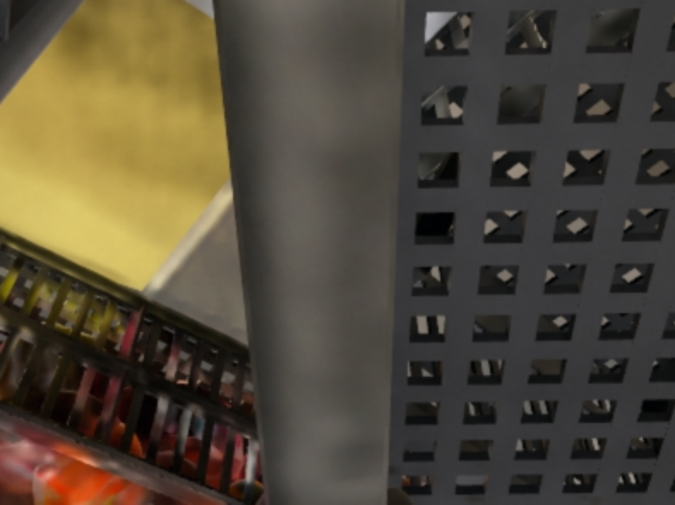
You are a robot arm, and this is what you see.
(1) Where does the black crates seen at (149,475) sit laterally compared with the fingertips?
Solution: To line the gripper up with the black crates seen at (149,475), it needs to move 7.9 cm left.
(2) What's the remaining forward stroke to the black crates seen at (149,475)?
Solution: The forward offset of the black crates seen at (149,475) from the gripper's fingertips along the tool axis is 20.7 cm.
